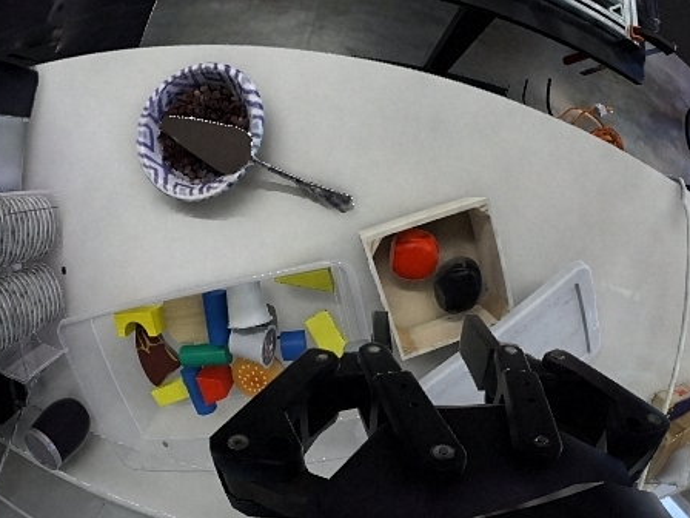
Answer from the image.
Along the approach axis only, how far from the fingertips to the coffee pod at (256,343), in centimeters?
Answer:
16 cm
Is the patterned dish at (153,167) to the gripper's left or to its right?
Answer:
left
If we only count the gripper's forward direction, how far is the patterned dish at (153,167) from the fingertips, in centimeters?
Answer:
18 cm
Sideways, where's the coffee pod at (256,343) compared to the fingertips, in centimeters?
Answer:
left by 15 cm
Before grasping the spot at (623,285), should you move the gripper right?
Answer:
yes
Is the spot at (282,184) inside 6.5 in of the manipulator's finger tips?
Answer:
no
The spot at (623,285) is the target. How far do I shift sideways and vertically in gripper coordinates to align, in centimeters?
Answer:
right by 36 cm, down by 6 cm
